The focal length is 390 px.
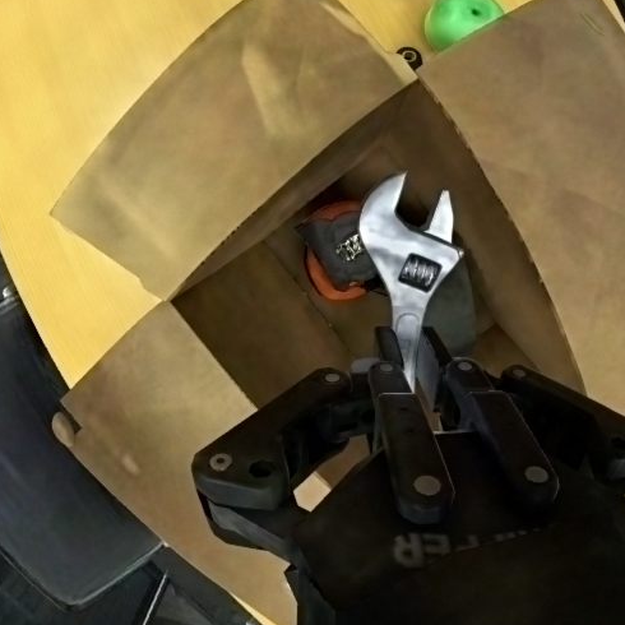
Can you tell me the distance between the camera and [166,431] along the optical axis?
188 millimetres

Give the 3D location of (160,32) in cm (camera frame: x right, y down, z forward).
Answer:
(-17.8, -33.4, 34.8)

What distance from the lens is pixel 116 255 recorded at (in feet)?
0.54

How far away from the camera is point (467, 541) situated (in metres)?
0.06

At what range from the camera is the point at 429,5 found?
1.035 feet

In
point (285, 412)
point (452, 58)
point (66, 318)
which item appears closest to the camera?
point (285, 412)

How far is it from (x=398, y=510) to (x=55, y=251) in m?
0.54

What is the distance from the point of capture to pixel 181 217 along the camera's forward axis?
0.540 feet

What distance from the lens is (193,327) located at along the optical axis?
8.15 inches

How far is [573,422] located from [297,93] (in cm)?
16.1

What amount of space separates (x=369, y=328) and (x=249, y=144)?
301 mm

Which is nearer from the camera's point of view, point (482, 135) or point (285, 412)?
point (285, 412)

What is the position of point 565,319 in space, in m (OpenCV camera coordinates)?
(0.129, 0.001, 0.167)

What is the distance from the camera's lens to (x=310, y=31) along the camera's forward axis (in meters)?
0.13

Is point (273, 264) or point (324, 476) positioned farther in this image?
point (273, 264)

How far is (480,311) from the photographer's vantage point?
1.335ft

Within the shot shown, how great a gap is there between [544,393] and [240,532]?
3.89 inches
